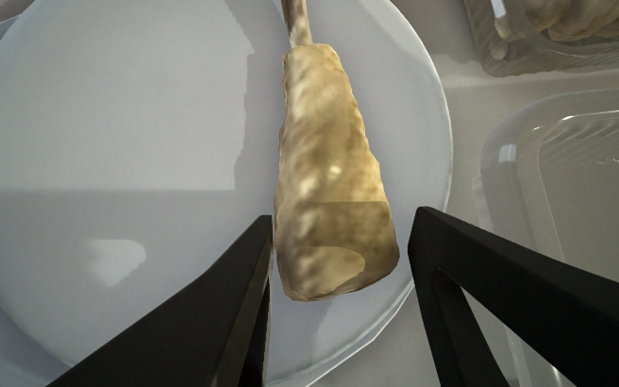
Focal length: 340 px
**Question:** Of the surface at (108, 88) and the surface at (472, 385), which has the smaller depth?
**Answer:** surface at (472, 385)

**Question:** Estimate the distance that separates the surface at (472, 385) and the surface at (108, 88). (in inches) Leave out the unit.
**Answer:** 5

**Question:** What's the z-distance of the shrimp at (324, 213) from the camera? (in inches) Leave out the unit.
**Answer:** 3

**Question:** I'd like the distance from the camera to the surface at (318, 123). (in inches) Leave out the unit.
**Answer:** 4

